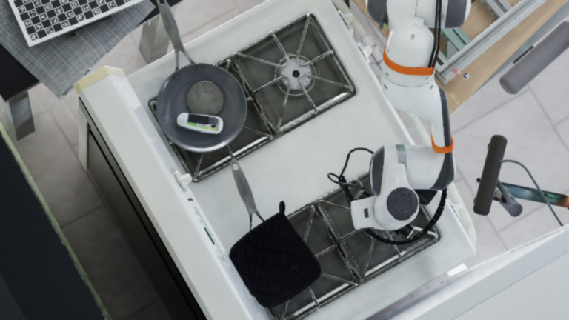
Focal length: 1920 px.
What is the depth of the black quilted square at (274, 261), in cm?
427.7
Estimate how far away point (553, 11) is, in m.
4.686
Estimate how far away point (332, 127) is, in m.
4.484
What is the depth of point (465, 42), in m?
4.615
